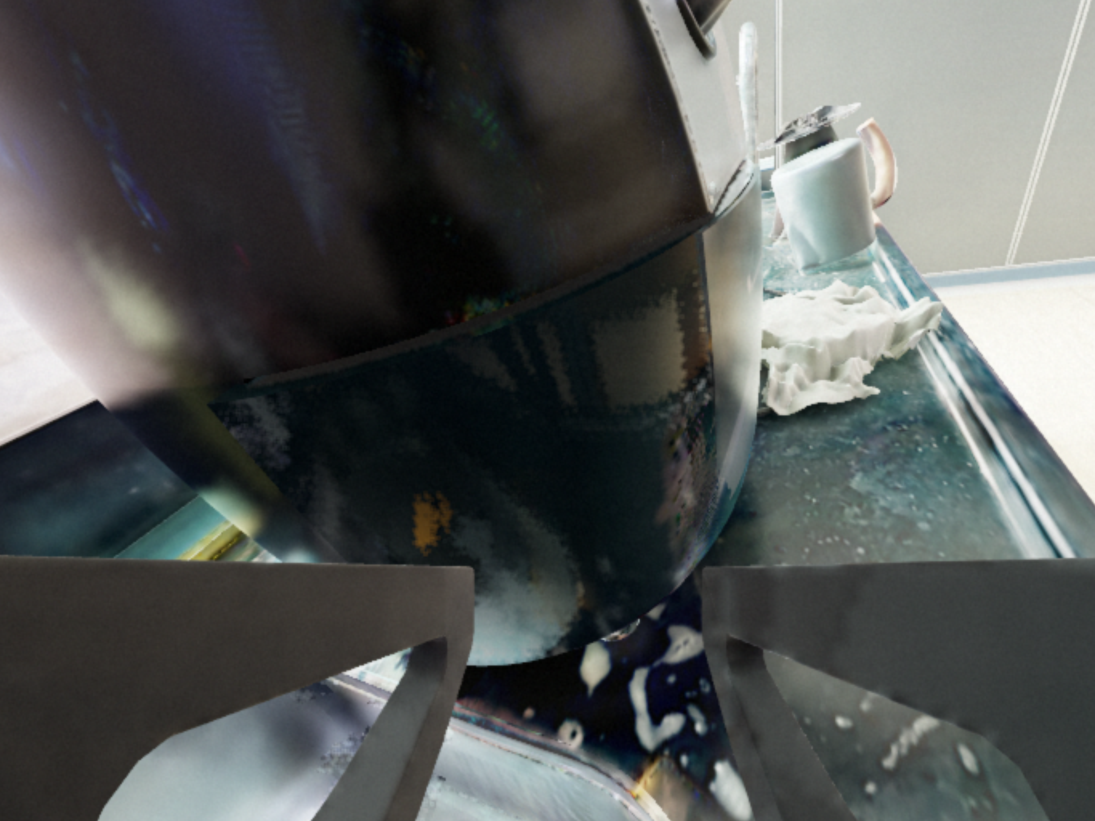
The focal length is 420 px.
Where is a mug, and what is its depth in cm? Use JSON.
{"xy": [832, 209], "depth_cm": 42.9}
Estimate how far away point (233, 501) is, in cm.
13.0
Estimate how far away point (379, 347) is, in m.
0.085
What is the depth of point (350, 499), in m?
0.097
